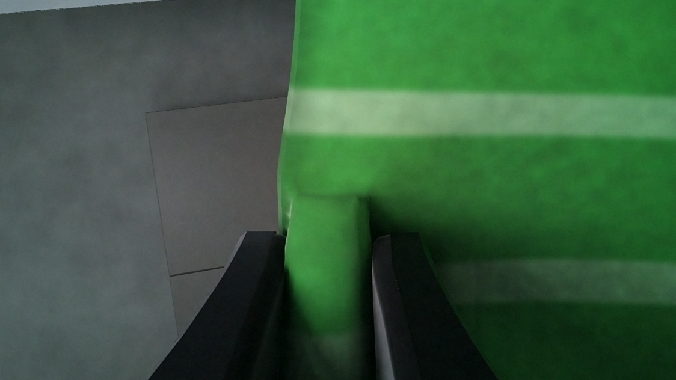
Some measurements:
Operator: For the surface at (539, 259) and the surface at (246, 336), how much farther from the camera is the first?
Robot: roughly 1.3 inches
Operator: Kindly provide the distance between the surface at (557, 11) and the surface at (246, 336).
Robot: roughly 2.4 inches
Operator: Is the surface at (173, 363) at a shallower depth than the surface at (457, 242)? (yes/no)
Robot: yes
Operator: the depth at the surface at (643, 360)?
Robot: roughly 4.6 inches
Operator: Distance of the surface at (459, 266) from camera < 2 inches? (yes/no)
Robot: no
